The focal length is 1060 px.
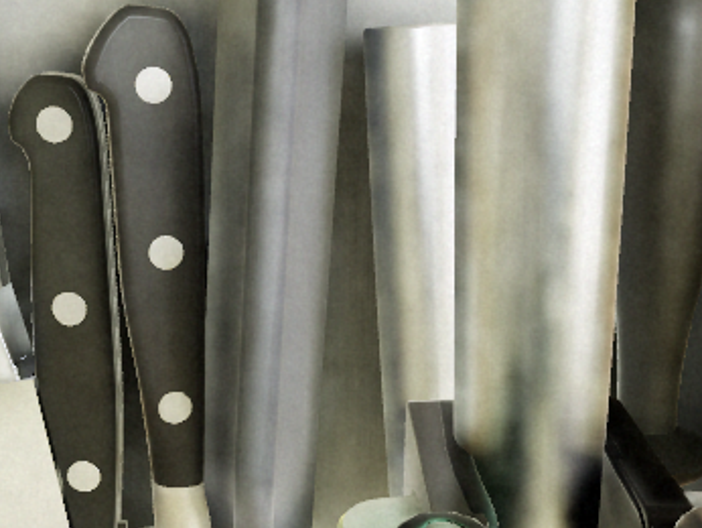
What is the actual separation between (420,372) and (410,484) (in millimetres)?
64

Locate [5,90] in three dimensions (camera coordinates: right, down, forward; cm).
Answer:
(-7.3, -3.7, 22.4)

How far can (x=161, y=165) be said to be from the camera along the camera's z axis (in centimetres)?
21.2

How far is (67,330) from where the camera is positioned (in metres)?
0.224

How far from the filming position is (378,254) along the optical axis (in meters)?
0.219

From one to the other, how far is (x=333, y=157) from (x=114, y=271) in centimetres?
5.4

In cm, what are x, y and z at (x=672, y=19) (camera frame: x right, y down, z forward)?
(6.0, -4.6, 20.2)

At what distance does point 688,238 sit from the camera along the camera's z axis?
0.213m

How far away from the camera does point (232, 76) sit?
212mm

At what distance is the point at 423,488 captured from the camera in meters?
0.140

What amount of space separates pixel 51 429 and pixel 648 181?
5.33 inches

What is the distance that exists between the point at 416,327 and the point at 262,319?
0.032 metres

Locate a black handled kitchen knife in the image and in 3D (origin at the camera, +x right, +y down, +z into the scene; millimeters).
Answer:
(155, 206), at (-40, -12, 213)

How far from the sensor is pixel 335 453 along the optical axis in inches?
9.72

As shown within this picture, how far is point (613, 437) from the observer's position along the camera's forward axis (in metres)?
0.150
